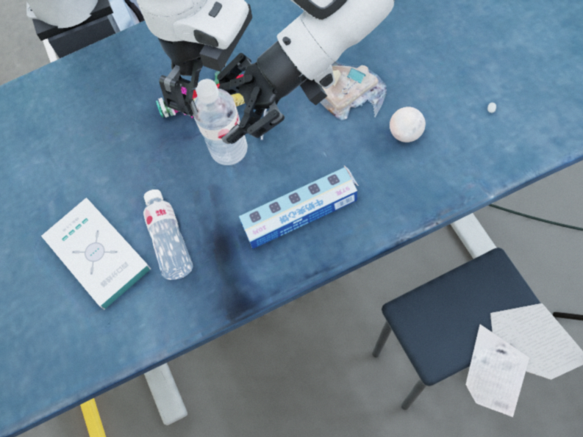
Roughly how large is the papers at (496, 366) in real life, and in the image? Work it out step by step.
Actual span ≈ 14.1 cm
Edge pixels: (486, 407), (504, 340)
Span in pixels = √((504 - 486)² + (407 - 340)²) = 69 px
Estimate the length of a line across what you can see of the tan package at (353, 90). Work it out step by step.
Actual span ≈ 12.1 cm
Edge pixels: (342, 120), (364, 65)
Span in pixels = √((364 - 342)² + (120 - 65)²) = 59 px
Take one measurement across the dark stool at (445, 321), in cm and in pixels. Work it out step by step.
Actual span ≈ 30.0 cm
Edge pixels: (403, 351), (518, 271)
Span in pixels = √((518 - 403)² + (351 - 271)²) = 140 px
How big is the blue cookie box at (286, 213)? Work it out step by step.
Actual span ≈ 21.5 cm
Edge pixels: (246, 233), (355, 180)
Span in pixels = √((355 - 246)² + (233 - 180)²) = 121 px
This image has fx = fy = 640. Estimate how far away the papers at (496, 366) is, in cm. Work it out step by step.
Depth = focal length × actual span / span in pixels = 640 × 14.1 / 69 = 130.8 cm
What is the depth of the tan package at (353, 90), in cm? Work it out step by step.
Depth = focal length × actual span / span in pixels = 640 × 12.1 / 59 = 131.3 cm
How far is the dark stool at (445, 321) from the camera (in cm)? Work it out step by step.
Depth = focal length × actual span / span in pixels = 640 × 30.0 / 140 = 137.1 cm
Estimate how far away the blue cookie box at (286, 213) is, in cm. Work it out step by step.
Depth = focal length × actual span / span in pixels = 640 × 21.5 / 121 = 113.7 cm
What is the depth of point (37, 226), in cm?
122.9
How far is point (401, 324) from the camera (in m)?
1.350
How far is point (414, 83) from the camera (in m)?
1.244
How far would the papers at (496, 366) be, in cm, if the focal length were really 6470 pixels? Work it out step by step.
Depth = focal length × actual span / span in pixels = 6470 × 14.1 / 69 = 1322.1 cm
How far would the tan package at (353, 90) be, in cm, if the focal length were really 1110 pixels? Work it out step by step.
Depth = focal length × actual span / span in pixels = 1110 × 12.1 / 59 = 227.6 cm
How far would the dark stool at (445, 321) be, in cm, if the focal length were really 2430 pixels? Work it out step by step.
Depth = focal length × actual span / span in pixels = 2430 × 30.0 / 140 = 520.7 cm
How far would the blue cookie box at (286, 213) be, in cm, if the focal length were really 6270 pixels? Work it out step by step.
Depth = focal length × actual span / span in pixels = 6270 × 21.5 / 121 = 1114.1 cm
